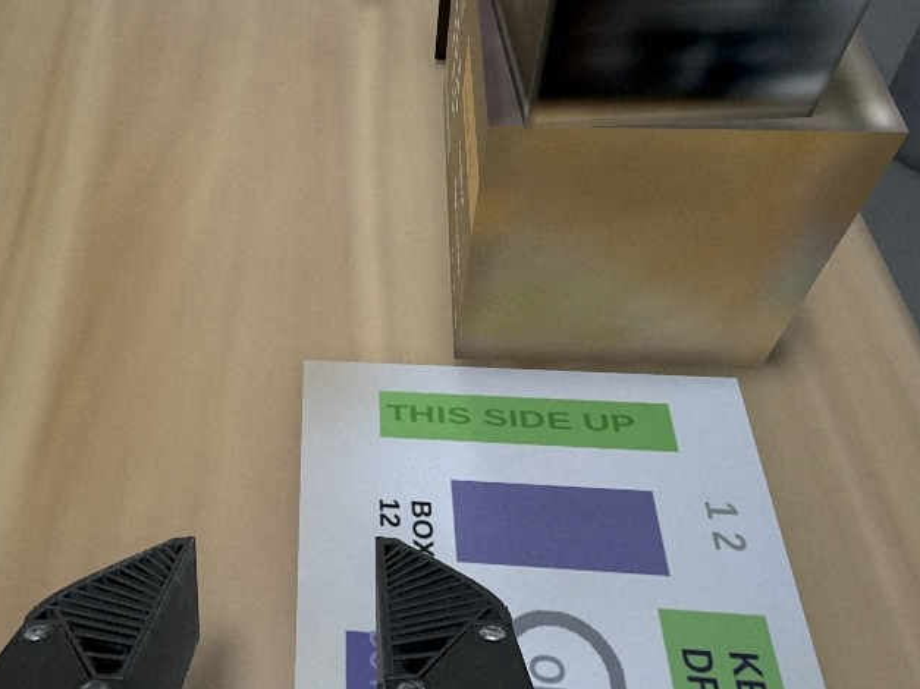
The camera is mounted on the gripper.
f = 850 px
**Question:** How far ahead along the tool axis is the brown box near (x=734, y=204) from the TCP?
**Answer:** Around 5.8 centimetres.

**Question:** The spot at pixel (x=722, y=458): how far in front of the fingers, along the direction the hand points?
**Answer:** Around 7.0 centimetres.

**Question:** What up/down adjustment of the end effector, in its own frame, centers it on the brown box near (x=734, y=204)?
**Answer:** 8.5 centimetres up.

**Question:** How much should the hand move in the plane perpendicular to the gripper's axis to point right at the spot at pixel (x=722, y=458)?
**Answer:** 12.5 centimetres to the right, then 0.9 centimetres up.

